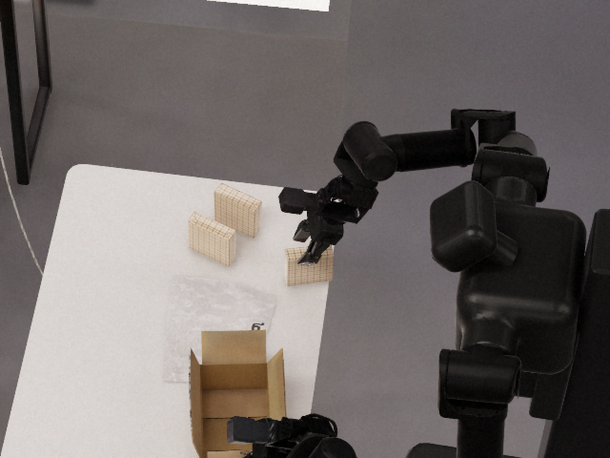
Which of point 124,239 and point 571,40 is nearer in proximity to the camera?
point 124,239

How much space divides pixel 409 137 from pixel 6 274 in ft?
5.145

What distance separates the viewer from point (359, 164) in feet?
14.050

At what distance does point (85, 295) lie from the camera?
4.538m

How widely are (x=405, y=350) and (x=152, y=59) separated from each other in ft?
3.773

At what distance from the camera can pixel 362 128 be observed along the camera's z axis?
14.206 feet

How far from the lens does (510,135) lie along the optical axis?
4.262 metres

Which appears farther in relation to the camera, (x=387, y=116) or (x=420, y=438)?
(x=387, y=116)

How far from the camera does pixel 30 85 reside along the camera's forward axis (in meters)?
5.867

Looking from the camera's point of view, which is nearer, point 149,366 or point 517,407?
point 149,366

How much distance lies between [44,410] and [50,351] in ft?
0.467

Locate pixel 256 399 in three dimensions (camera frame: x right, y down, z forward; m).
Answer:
(-0.098, 0.348, 4.393)

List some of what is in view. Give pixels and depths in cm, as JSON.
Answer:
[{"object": "beige plaid box", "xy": [209, 244], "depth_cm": 455.6}]

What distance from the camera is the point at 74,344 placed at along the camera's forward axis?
14.647 ft

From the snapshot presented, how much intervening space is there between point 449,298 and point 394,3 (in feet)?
3.312

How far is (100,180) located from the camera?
4715 mm

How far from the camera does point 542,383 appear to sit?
402.9 centimetres

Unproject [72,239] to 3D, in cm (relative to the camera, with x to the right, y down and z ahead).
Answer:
(-49.9, 2.4, 462.0)
